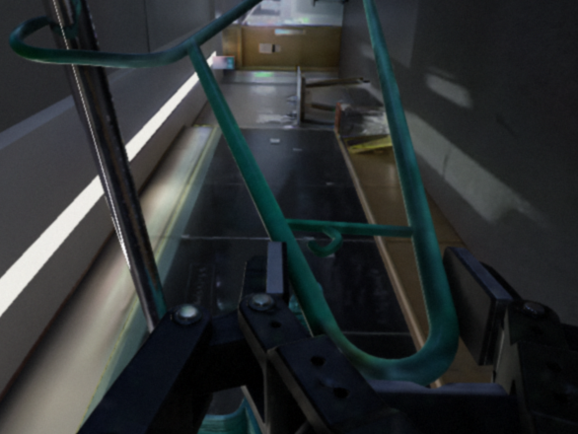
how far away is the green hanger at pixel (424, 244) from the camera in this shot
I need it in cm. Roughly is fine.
17
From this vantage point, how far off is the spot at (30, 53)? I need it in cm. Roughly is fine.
25
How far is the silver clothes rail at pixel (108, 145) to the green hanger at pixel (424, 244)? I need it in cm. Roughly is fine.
25
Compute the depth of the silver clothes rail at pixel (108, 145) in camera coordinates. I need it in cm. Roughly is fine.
33
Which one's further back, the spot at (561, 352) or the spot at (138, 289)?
spot at (138, 289)
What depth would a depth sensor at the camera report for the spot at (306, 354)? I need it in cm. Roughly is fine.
9
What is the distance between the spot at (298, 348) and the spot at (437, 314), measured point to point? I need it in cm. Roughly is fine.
7
